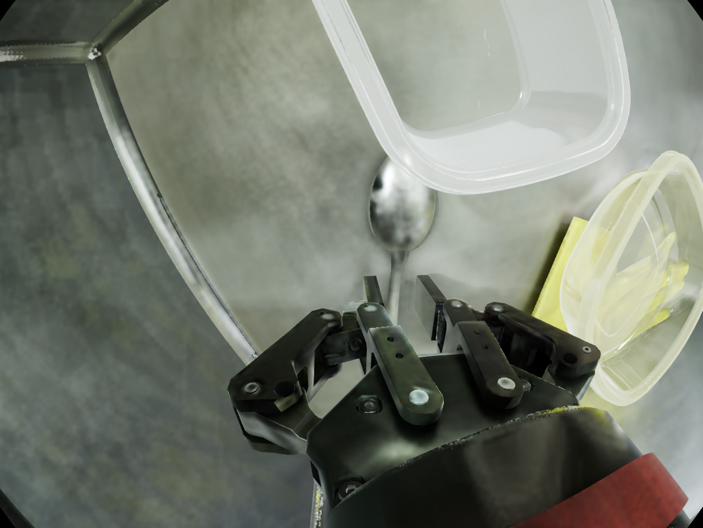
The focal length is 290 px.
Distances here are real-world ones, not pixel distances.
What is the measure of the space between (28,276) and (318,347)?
13.3cm

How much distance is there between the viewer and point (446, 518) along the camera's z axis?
0.088ft

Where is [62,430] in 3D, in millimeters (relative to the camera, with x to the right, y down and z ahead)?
(-116, 67, 62)

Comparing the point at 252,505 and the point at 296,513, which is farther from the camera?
the point at 296,513

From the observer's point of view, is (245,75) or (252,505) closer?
(245,75)

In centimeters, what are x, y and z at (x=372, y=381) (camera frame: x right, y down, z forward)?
(0.6, 3.6, 8.5)

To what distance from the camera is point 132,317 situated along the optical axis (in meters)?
0.12

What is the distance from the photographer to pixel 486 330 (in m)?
0.10

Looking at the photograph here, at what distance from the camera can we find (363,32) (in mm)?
115

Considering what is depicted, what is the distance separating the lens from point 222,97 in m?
0.13

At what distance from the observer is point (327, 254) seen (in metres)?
0.17

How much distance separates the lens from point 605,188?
0.15 metres

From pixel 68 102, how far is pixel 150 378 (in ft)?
0.53

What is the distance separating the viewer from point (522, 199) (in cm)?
15.8

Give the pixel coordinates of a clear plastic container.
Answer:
(561, 51)

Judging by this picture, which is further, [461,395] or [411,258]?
[411,258]

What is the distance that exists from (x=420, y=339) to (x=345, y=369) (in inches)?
2.50

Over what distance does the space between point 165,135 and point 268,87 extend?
0.223 ft
